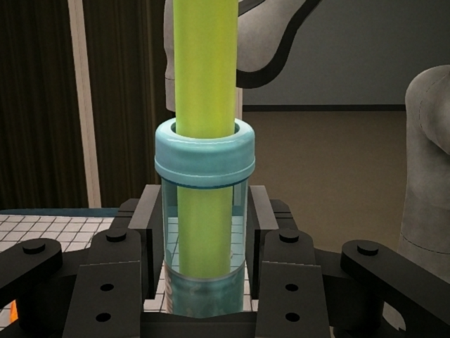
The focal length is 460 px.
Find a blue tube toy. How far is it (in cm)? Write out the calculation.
Location: (212, 168)
Opposite edges: (154, 159), (255, 159)
Span in pixels = 255 − 154 = 101 px
True span ≈ 3.0 cm
Depth = focal length × true span / span in pixels = 460 × 3.0 / 101 = 13.7 cm
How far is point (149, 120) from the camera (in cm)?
146.7
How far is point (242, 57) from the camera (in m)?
0.531
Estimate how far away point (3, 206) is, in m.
1.202
